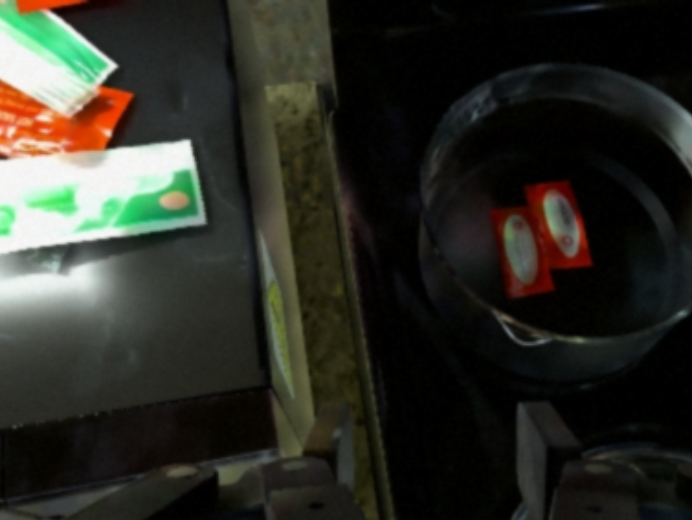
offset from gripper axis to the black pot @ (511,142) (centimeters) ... 7.2 right, then 10.3 up
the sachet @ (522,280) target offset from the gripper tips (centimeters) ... 7.5 right, then 0.1 up, then 34.7 forward
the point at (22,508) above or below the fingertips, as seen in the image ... below
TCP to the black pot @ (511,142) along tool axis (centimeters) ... 40.2
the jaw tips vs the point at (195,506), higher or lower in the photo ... higher
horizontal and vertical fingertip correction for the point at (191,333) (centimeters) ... 9.0 left, then 0.8 up
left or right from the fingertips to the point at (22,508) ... left
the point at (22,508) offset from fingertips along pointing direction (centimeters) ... 6.6
